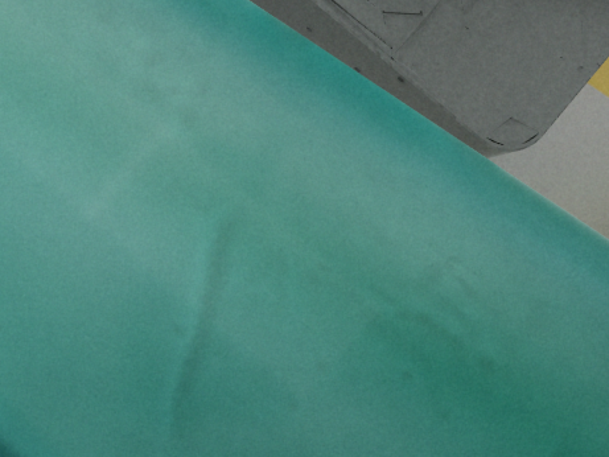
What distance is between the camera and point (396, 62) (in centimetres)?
66.0

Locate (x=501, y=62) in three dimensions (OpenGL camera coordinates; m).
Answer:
(0.219, 0.189, -0.676)

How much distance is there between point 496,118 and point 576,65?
0.111 m

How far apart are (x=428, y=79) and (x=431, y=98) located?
2.1 centimetres

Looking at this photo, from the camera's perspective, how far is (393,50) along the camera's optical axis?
66.0 centimetres

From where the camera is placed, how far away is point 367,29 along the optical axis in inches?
25.76

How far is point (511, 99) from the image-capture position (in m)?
0.677

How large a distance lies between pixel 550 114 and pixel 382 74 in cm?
19.2

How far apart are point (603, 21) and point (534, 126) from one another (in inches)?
5.64

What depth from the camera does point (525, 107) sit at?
680 millimetres

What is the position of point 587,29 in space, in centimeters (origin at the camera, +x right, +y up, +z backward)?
(31.6, 22.7, -69.1)

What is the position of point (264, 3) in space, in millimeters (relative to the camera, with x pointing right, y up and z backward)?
(-54, 299, -742)

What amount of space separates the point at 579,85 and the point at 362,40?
0.823 ft

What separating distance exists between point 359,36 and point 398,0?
0.060 m

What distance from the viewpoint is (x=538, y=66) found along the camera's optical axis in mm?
682

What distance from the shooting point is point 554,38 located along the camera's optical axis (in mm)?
684

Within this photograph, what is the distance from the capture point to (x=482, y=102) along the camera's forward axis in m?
0.673

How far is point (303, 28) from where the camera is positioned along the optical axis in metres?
0.730
